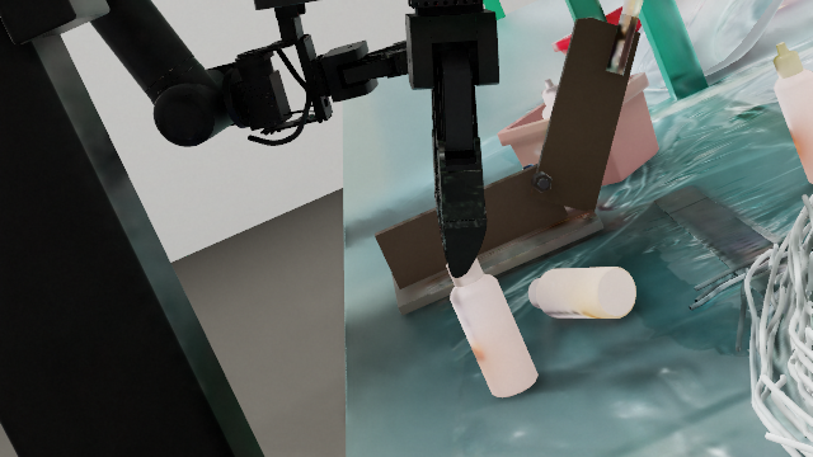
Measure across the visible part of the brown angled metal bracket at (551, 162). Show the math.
True size ≈ 22.4 cm
Edges: (533, 258), (580, 17)
Apparent size = √((580 - 533)² + (258 - 17)²) = 246 px
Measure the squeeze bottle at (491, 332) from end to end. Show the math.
True size ≈ 8.9 cm
Edges: (466, 273), (518, 393)
Apparent size = √((518 - 466)² + (393 - 273)²) = 131 px
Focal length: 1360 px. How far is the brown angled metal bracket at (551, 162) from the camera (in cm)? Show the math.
Distance = focal length · true size / apparent size = 1360 · 22.4 / 246 = 123.8 cm
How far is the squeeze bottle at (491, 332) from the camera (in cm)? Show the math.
Distance = focal length · true size / apparent size = 1360 · 8.9 / 131 = 92.4 cm
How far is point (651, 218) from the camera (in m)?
1.191
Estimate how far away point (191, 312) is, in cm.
134.4
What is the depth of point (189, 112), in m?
1.609
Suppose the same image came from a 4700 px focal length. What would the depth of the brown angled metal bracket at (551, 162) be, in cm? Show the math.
Distance = focal length · true size / apparent size = 4700 · 22.4 / 246 = 428.0 cm
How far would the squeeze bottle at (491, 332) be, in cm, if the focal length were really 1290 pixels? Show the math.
Distance = focal length · true size / apparent size = 1290 · 8.9 / 131 = 87.6 cm
